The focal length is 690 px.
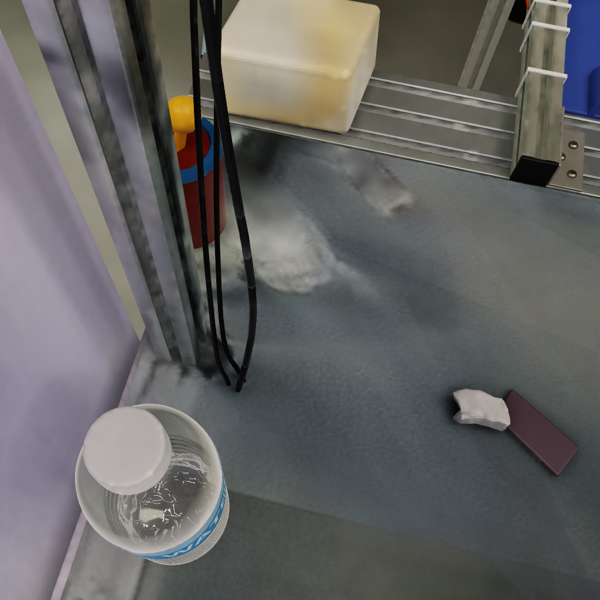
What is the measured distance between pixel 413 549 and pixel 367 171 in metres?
0.293

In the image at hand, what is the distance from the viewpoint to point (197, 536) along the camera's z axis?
1.059ft

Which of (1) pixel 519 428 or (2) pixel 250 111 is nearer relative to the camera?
(1) pixel 519 428

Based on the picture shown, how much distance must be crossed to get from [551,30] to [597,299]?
25.9 cm

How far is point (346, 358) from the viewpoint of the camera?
0.494 metres

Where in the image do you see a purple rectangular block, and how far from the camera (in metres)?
(542, 435), 0.472 metres

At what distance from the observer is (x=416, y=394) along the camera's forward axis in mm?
485

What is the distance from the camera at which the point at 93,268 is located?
1.409 feet

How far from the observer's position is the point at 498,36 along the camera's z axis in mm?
962

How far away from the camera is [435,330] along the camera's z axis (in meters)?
0.507

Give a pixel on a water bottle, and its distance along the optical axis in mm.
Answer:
(142, 490), 256 mm

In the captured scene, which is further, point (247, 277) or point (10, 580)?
point (10, 580)

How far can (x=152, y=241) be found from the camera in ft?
1.084

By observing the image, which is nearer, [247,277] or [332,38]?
[247,277]

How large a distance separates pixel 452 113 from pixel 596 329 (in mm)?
221

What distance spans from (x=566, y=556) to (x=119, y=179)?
0.361 meters

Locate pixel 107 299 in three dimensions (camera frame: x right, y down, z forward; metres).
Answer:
(-0.131, -0.001, 0.468)

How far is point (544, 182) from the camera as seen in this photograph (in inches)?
22.24

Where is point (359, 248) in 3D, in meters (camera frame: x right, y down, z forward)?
(0.046, -0.040, 0.533)
